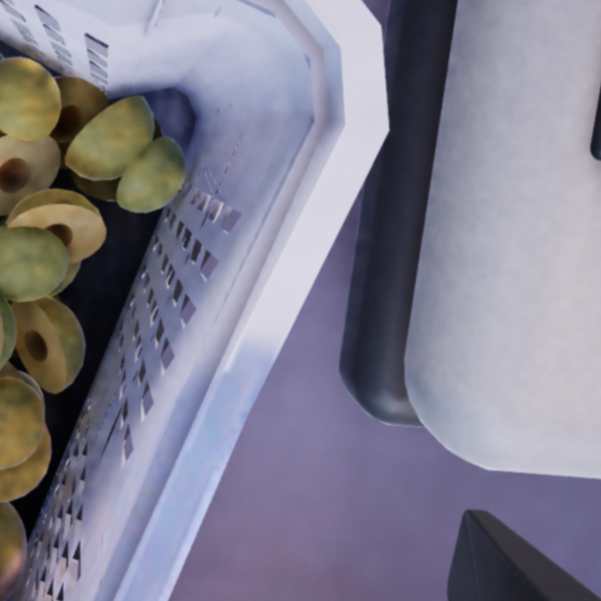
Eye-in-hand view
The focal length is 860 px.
Query: how much to nudge the hand left or right for pixel (503, 391)
I need it in inches.
Result: 4.5 in to the right.
Query: How far are the gripper fingertips from pixel (434, 84)? I need it in inches.
Result: 13.2 in.
Query: gripper pushed 5 in where it points... still short of pixel (503, 391)? (Y/N)
Result: Y.
